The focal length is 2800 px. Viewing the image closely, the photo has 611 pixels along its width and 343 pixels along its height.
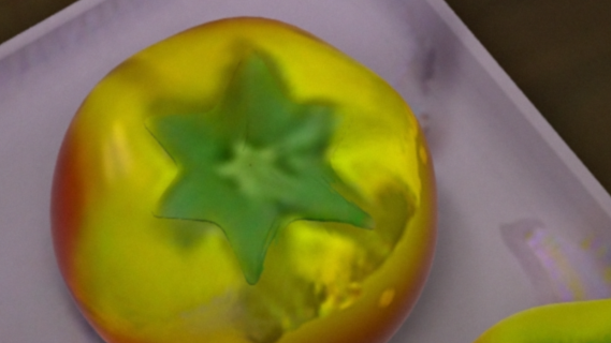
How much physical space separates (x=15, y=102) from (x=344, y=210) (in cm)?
10.1

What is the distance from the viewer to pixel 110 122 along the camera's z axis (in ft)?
1.671

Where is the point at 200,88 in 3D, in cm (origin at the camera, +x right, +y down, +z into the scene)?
(-1.9, -1.5, 50.8)

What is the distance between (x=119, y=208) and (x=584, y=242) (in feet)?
0.351

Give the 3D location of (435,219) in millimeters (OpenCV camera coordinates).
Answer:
(24, 9, 524)

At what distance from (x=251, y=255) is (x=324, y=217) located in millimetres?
15

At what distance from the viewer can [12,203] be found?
56.4cm

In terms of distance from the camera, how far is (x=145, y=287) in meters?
0.504

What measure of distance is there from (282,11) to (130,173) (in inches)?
3.67

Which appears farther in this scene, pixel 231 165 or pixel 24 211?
pixel 24 211

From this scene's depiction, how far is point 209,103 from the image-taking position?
0.507 metres

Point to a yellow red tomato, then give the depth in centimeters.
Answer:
(260, 129), 50.7 centimeters

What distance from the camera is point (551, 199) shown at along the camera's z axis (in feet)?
1.856

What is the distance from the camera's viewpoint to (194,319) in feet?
1.652

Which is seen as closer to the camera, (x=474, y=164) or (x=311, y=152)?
(x=311, y=152)

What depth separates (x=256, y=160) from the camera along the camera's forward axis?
0.504 metres

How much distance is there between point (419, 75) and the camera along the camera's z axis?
58.0 centimetres
